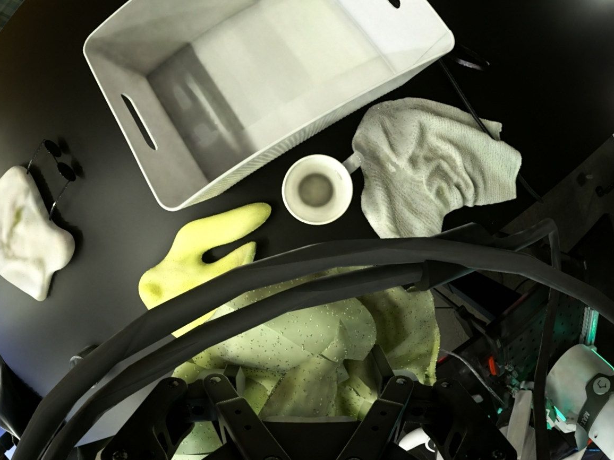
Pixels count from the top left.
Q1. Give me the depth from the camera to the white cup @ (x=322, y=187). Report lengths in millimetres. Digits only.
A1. 437

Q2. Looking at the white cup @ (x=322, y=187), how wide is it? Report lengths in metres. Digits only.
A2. 0.080

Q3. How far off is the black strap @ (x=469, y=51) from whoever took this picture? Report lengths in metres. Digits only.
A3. 0.377

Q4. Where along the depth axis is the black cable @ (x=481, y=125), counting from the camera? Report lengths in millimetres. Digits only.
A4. 391

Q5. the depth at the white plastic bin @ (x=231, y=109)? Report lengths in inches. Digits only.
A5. 16.4

